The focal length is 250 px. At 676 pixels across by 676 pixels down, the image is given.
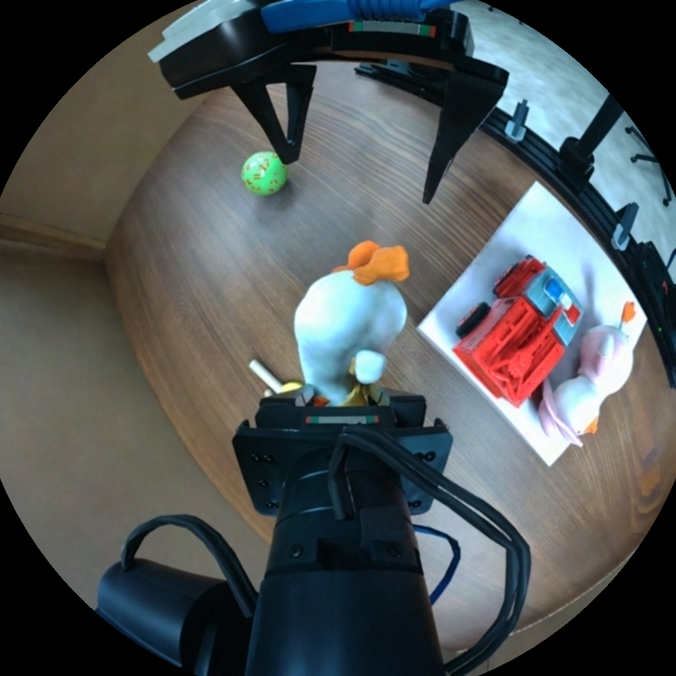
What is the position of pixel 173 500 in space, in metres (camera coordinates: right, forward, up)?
(-0.273, 0.294, -0.268)

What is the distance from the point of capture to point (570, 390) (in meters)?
0.124

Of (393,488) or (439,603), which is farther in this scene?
(439,603)

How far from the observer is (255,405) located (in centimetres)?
34.3

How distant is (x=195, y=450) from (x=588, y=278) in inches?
24.03

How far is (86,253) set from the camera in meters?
0.447

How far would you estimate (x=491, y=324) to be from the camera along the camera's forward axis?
0.122 m

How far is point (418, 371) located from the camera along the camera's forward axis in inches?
10.96

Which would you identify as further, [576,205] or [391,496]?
[576,205]

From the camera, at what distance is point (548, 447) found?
0.155 meters

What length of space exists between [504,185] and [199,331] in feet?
1.650

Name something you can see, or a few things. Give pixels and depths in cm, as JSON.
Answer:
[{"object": "green ball", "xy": [272, 173], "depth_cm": 27.6}, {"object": "red toy fire truck", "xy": [496, 334], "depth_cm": 11.5}, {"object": "white duck toy", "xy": [352, 339], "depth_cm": 14.9}]

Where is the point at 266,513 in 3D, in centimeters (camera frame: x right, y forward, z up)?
(-4.2, 11.8, -10.2)

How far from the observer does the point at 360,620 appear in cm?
3.3

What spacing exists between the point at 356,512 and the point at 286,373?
0.269 meters

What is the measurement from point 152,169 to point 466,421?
34.56 inches

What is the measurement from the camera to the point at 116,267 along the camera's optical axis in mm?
479

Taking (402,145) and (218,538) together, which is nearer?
(218,538)
